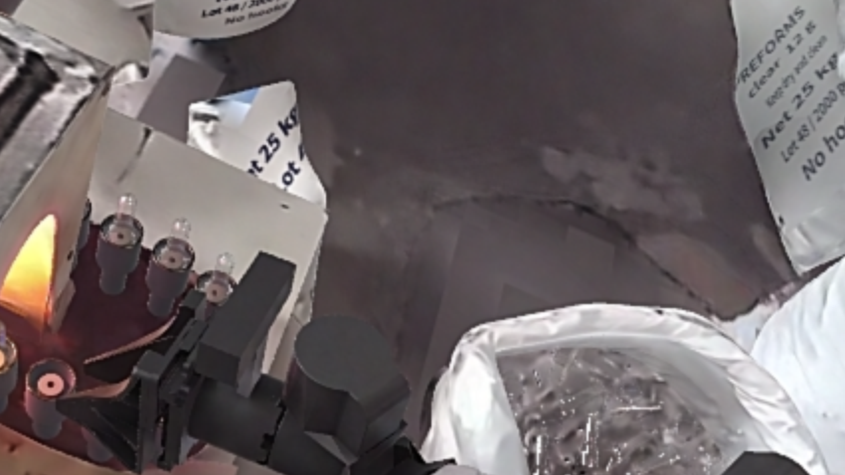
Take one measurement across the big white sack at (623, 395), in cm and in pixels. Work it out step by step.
True size ≈ 40.6 cm
Edge pixels: (429, 382), (797, 407)
Apparent size = sqrt((797 - 429)^2 + (407 - 382)^2) = 369 px
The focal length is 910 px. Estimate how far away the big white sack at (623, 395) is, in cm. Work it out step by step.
Distance from the camera = focal length * true size / apparent size = 910 * 40.6 / 369 = 100.1 cm
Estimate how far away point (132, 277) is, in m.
0.916
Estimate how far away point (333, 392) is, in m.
0.509
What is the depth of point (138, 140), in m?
0.960
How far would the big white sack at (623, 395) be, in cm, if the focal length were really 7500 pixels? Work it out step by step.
Distance from the camera = focal length * true size / apparent size = 7500 * 40.6 / 369 = 825.2 cm
